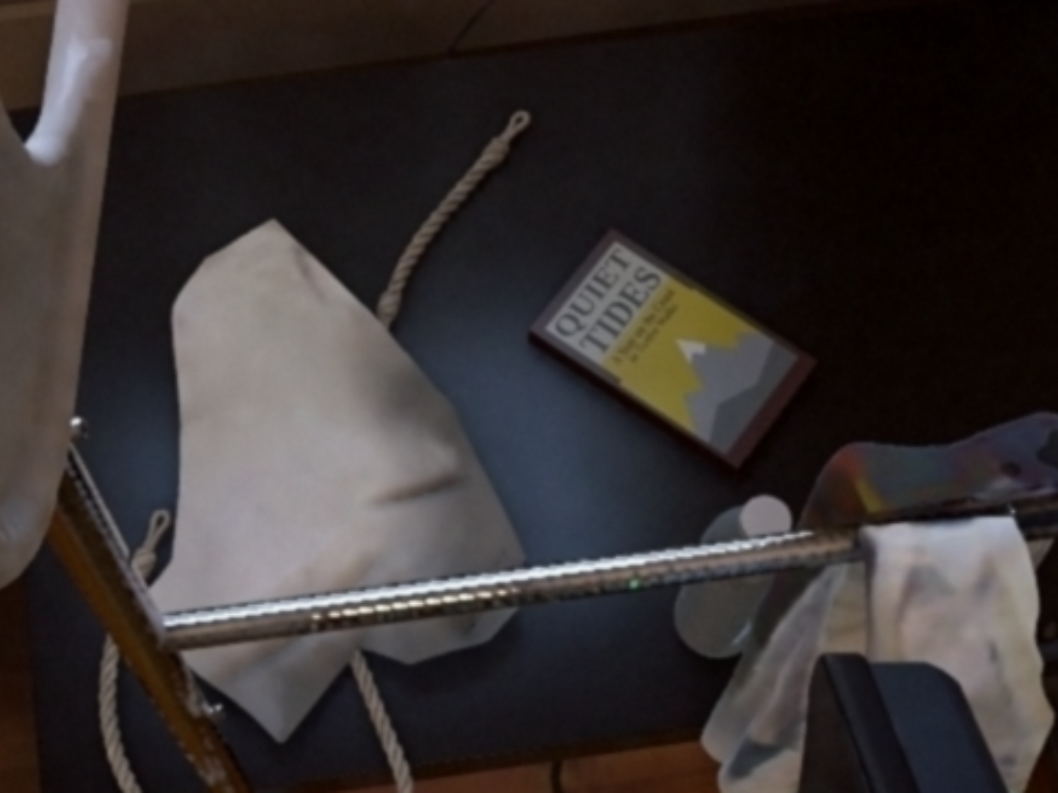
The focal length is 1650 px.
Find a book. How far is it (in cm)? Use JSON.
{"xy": [723, 366], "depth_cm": 119.4}
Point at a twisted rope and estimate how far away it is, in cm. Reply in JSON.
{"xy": [362, 673], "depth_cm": 112.9}
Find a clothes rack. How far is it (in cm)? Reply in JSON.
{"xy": [106, 550], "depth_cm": 60.3}
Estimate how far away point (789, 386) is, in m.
1.190
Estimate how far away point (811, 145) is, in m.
1.274
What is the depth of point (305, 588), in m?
1.114
